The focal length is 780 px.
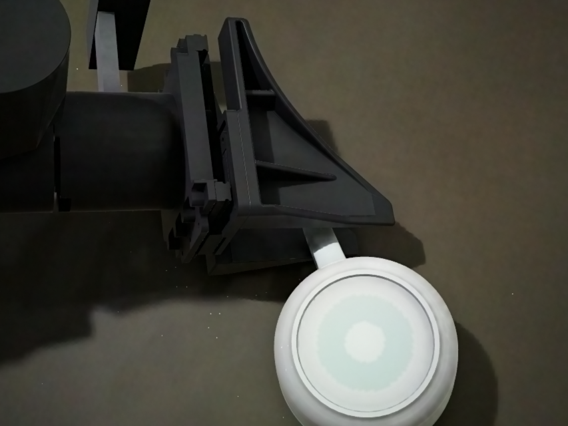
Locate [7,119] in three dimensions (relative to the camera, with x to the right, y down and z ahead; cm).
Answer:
(-10.1, -3.4, 28.5)

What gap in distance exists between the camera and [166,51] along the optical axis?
1.590ft

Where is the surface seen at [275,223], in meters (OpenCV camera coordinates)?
(-0.004, 0.005, 0.351)

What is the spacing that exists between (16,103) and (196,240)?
111mm

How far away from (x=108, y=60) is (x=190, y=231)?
0.307 ft

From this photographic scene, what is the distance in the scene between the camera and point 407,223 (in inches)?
16.77

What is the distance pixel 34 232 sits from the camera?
0.454 metres

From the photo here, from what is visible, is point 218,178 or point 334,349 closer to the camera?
point 334,349

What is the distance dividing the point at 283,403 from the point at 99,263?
131 millimetres

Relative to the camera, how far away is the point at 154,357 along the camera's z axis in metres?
0.419

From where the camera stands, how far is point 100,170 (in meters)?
0.347

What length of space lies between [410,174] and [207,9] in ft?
0.553

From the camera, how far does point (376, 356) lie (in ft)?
1.081

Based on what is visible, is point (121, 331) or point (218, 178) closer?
point (218, 178)

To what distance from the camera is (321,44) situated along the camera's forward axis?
0.472 metres

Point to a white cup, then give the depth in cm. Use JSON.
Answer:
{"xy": [341, 349], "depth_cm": 33.2}

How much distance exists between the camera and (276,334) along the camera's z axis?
1.133 feet

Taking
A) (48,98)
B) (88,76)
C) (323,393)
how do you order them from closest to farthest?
(48,98) → (323,393) → (88,76)
